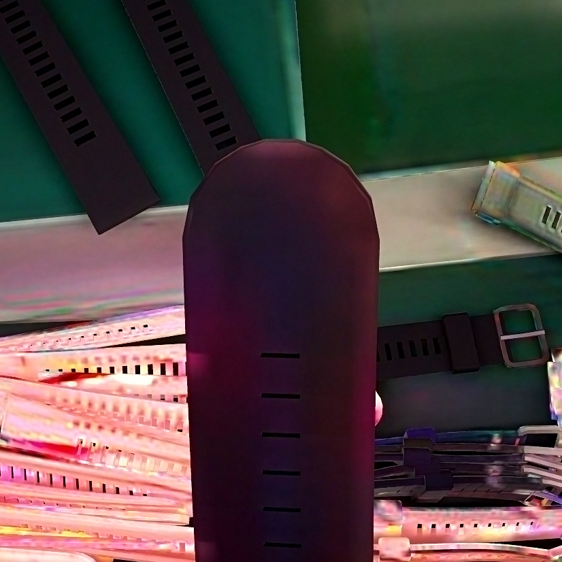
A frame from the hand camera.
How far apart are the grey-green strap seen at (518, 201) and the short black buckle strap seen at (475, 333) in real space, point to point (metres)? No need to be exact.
0.06 m.
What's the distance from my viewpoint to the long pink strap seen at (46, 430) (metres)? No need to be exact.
0.28 m.
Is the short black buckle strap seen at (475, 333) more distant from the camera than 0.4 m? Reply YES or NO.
NO.
